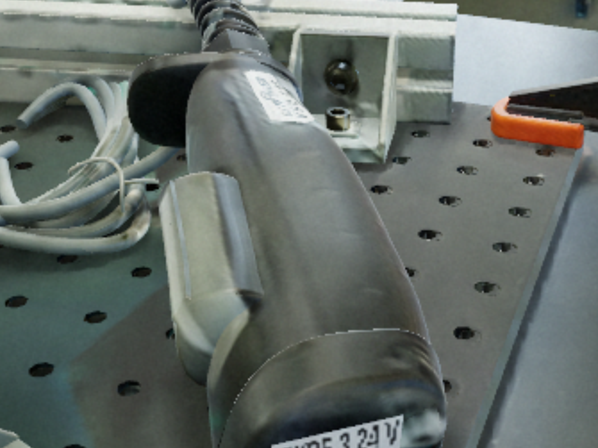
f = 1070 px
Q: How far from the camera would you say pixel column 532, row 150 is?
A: 405 mm
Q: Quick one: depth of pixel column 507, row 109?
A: 415 mm
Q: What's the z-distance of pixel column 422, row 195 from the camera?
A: 374 mm
